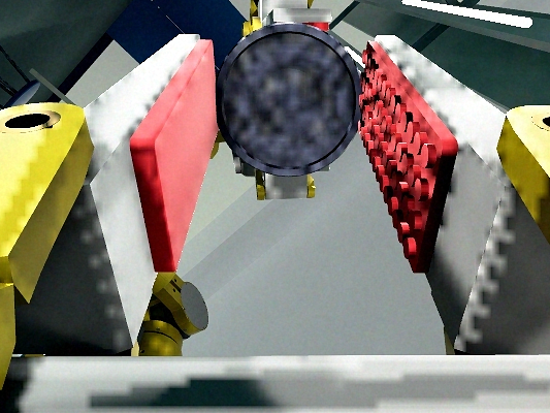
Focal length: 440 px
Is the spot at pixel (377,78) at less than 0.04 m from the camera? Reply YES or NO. NO
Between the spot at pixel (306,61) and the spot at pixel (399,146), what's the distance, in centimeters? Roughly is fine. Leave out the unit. 4
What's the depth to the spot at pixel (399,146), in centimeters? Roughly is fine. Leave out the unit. 7
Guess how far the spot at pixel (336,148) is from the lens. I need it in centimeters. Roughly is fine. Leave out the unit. 11
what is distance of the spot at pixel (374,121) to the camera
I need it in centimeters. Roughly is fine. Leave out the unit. 9
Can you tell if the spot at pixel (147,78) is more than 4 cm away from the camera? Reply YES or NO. YES
